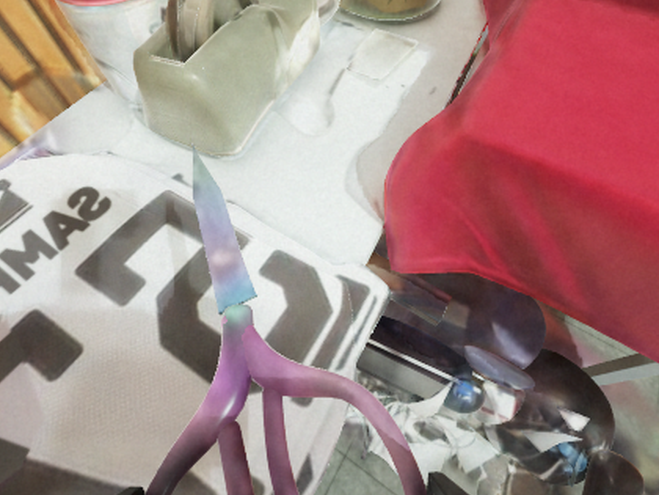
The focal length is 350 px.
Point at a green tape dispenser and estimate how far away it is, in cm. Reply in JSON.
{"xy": [272, 40], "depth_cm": 28.9}
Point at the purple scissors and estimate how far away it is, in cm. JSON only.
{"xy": [267, 371], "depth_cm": 8.3}
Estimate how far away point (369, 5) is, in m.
0.409
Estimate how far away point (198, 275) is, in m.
0.226
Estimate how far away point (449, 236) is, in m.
0.258
